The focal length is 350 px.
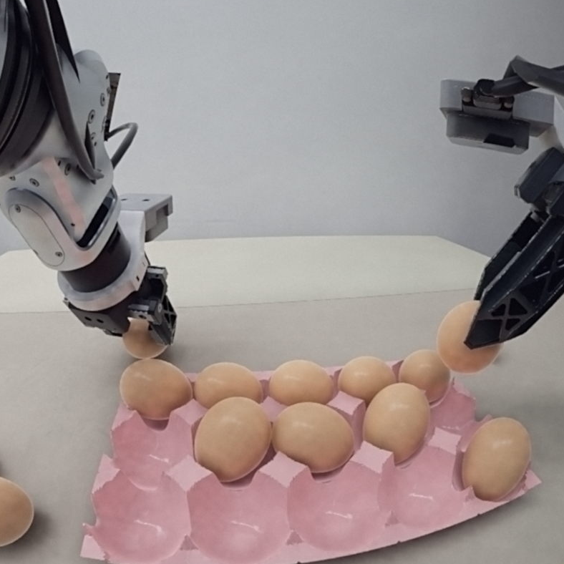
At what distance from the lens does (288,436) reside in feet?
0.537

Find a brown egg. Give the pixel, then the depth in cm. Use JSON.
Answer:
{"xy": [303, 424], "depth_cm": 16.5}

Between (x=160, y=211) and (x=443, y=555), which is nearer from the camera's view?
(x=443, y=555)

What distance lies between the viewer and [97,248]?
0.547 feet

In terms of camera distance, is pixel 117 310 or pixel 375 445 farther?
pixel 117 310

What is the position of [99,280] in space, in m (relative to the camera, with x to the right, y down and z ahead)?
(-0.108, -0.001, 0.185)

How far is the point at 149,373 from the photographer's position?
0.628 feet

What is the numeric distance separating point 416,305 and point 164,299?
0.327 metres

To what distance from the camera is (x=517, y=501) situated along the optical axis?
0.485ft

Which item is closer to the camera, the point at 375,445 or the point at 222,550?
the point at 222,550

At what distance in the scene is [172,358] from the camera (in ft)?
0.981

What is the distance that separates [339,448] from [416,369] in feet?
0.276

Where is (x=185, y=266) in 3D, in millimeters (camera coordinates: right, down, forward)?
(-158, -25, 553)

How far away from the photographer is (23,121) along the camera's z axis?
0.069 meters

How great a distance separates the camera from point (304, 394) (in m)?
0.198

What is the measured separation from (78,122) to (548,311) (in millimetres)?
584

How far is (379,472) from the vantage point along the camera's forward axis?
15.0 centimetres

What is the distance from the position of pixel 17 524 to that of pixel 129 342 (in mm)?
178
